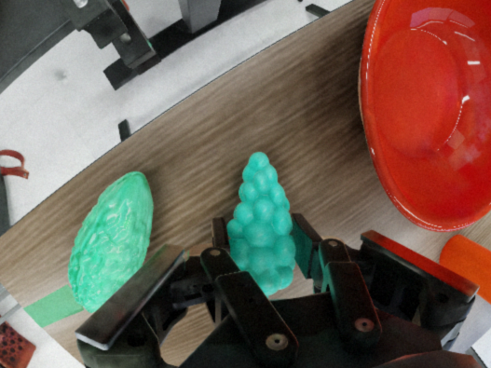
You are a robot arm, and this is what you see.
Query: Robot, how far are your fingertips from the red bowl at pixel <414, 60>?
1. 9.2 cm 2. 15.3 cm
Result: 2
Query: How far does the bar clamp at pixel <135, 49> sit to either side of the jaws?
1. left 7.8 cm 2. right 7.8 cm
Result: 1
Query: In the approach direction, what's the distance between the fingertips and the bar clamp at pixel <135, 49>?
1. 10.8 cm 2. 6.0 cm 3. 3.4 cm
Result: 2
